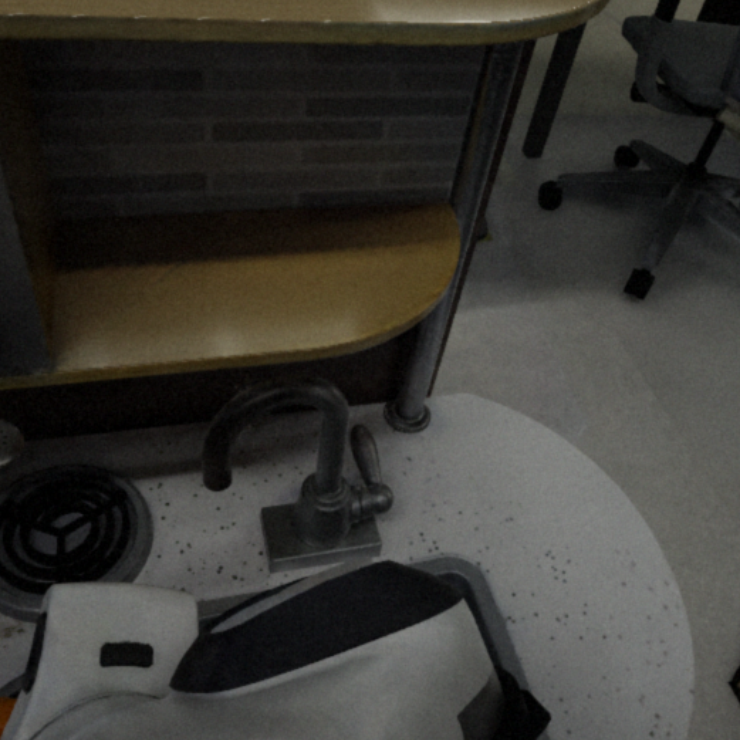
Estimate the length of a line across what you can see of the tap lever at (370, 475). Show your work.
True span ≈ 7.6 cm
Opposite edges: (362, 424), (377, 513)
Span in the image = √((377 − 362)² + (513 − 424)²) = 90 px
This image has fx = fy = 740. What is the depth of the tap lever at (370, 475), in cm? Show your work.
Distance from the camera = focal length × true span / span in the image = 740 × 7.6 / 90 = 62.5 cm
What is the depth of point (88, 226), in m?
0.461
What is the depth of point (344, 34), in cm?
28.7
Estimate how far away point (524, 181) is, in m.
2.117
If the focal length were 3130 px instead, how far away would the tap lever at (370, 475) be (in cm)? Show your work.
Distance from the camera = focal length × true span / span in the image = 3130 × 7.6 / 90 = 264.3 cm
